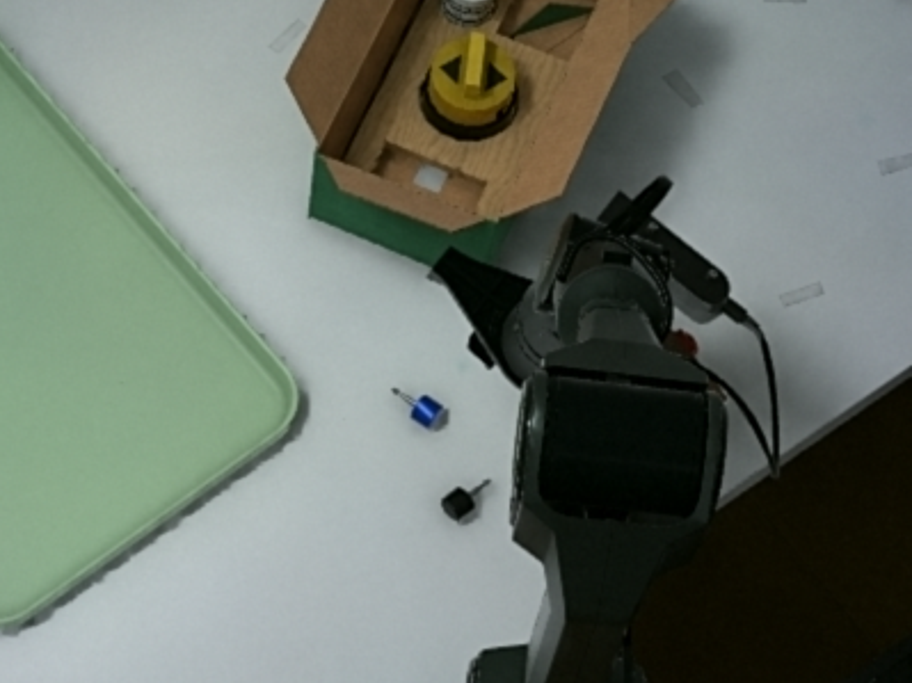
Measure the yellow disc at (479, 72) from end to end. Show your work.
Actual span ≈ 5.9 cm
Endpoints: (439, 113), (502, 50)
Span in the image = sqrt((502 - 439)^2 + (113 - 50)^2) = 89 px
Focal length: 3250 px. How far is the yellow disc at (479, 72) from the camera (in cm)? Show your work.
Distance = focal length * actual span / span in the image = 3250 * 5.9 / 89 = 215.4 cm
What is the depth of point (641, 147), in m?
2.166
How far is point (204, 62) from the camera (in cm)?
217.6
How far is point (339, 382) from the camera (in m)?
2.079
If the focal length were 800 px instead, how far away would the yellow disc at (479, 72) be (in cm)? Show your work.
Distance = focal length * actual span / span in the image = 800 * 5.9 / 89 = 53.0 cm
